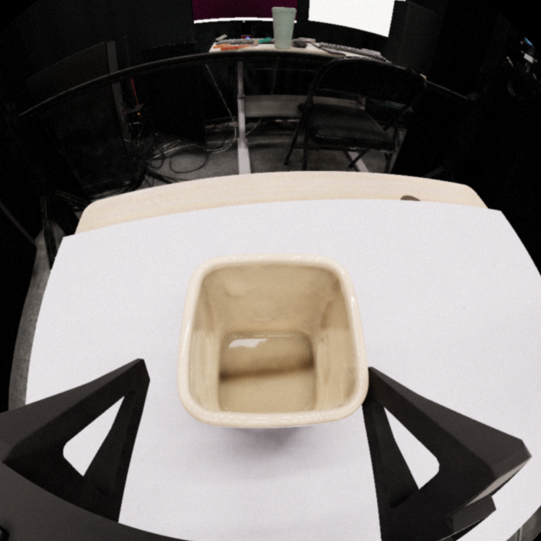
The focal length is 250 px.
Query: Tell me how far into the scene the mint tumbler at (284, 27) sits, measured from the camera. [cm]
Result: 64.8 cm
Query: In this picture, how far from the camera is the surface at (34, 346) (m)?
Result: 0.189 m
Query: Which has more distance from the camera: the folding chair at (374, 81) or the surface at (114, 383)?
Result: the folding chair at (374, 81)
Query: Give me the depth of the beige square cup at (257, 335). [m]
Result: 0.211 m
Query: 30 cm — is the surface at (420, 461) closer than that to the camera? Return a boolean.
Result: true
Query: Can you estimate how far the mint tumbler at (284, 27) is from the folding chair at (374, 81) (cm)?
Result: 38.8 cm
